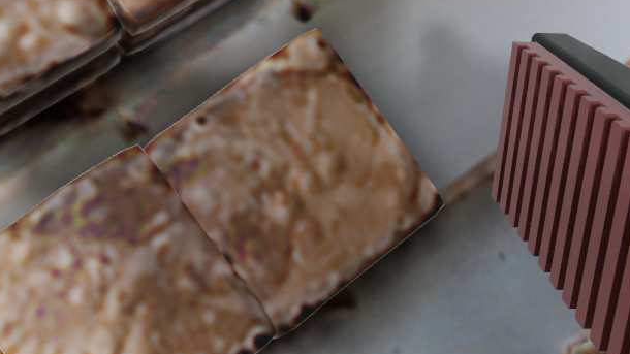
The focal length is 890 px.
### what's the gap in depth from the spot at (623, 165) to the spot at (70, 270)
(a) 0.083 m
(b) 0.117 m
b

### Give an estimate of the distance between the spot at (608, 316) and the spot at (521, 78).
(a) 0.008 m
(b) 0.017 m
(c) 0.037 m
c

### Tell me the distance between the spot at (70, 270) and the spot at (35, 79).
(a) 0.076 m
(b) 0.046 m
b

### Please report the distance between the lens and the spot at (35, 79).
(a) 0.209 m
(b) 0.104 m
a

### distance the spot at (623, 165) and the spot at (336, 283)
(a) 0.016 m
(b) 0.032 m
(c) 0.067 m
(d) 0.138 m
d

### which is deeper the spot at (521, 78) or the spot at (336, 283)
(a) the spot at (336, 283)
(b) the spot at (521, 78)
a

